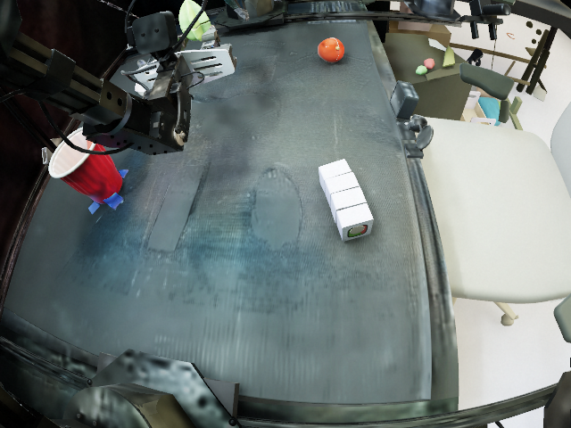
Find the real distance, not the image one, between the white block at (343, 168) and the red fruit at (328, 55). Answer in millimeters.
296

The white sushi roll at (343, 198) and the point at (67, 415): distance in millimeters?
383

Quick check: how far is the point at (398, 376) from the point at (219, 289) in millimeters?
228

